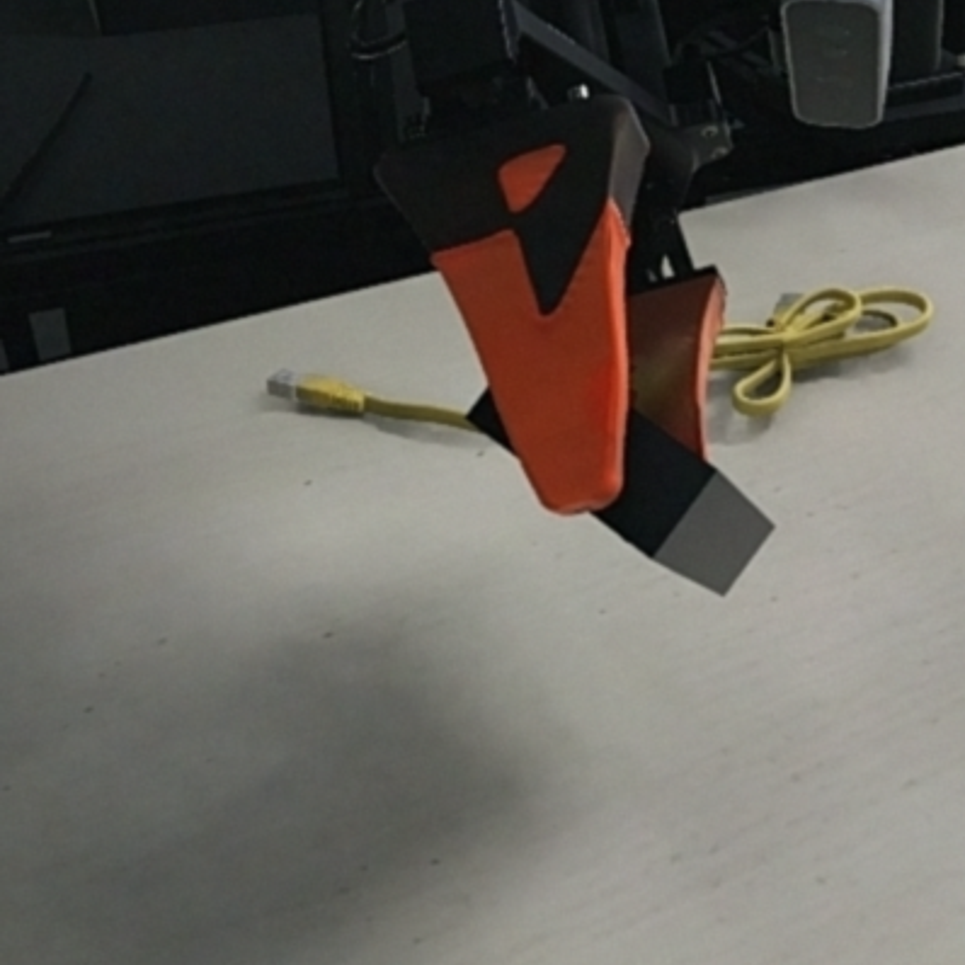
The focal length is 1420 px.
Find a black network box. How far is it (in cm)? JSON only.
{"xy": [689, 495], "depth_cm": 28.8}
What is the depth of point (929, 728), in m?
0.389
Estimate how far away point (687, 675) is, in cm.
41.0
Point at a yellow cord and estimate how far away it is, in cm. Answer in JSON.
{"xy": [764, 345], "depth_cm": 54.4}
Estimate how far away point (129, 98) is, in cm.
94.8
